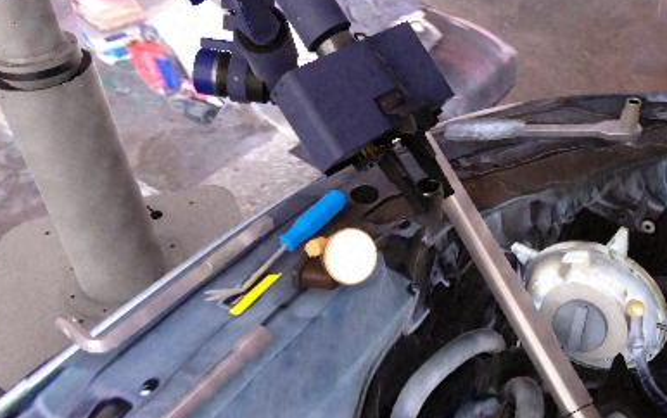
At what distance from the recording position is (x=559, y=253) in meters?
0.670

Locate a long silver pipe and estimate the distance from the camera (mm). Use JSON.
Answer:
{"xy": [463, 215], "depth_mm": 688}

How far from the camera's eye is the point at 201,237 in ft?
4.848

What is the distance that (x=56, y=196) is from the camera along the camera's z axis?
3.788 ft

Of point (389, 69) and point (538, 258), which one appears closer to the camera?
point (389, 69)

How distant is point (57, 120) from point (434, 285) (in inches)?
27.43

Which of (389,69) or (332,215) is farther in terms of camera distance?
(332,215)

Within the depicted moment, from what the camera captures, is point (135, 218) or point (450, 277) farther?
point (135, 218)

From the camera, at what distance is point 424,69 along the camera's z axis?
1.874 feet

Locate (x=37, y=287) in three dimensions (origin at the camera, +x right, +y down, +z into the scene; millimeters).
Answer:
(-631, 171, 1383)

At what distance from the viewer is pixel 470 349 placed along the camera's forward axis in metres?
0.644

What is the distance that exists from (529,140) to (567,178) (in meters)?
0.086

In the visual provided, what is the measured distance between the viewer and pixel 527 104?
87.9cm

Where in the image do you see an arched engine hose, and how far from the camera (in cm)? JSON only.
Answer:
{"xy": [448, 354], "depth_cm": 62.9}

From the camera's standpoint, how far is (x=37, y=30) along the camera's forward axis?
99.8cm

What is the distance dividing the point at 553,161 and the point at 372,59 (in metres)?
0.327

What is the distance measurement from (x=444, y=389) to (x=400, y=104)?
0.993 feet

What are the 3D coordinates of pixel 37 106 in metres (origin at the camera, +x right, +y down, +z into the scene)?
(-0.464, -0.161, 1.034)

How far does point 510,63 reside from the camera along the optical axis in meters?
2.008
